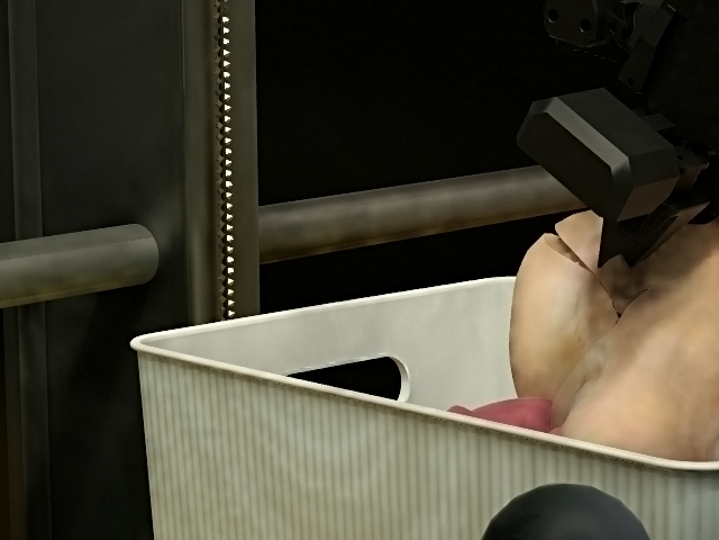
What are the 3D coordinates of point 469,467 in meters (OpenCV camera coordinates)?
(0.046, 0.083, 0.967)

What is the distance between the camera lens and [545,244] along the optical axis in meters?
1.102

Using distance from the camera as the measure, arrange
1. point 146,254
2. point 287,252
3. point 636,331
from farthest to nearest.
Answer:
point 287,252, point 146,254, point 636,331

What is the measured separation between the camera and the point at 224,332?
119.0 cm

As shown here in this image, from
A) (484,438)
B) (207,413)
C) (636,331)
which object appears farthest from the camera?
(207,413)

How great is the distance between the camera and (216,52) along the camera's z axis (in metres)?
1.373

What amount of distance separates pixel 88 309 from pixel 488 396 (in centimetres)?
27.2

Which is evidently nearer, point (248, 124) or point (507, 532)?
point (507, 532)

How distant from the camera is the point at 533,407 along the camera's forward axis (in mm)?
1050

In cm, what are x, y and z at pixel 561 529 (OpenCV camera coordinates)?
(4.0, 5.1, 45.7)

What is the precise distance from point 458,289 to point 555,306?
0.732 ft

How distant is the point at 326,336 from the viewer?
1.237m

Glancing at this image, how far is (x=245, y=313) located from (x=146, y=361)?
0.284 m

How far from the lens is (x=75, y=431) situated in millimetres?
1458

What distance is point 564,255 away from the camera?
3.583ft

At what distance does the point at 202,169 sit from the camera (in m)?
1.374

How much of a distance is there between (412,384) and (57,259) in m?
0.220

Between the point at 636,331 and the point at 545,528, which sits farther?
the point at 636,331

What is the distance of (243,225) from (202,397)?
0.316 m

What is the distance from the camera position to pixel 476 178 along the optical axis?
163.3 centimetres

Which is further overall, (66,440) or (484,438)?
(66,440)

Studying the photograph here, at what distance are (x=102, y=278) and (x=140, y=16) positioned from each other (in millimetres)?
158

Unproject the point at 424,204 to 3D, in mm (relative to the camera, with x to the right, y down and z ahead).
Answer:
(44, -45, 1574)
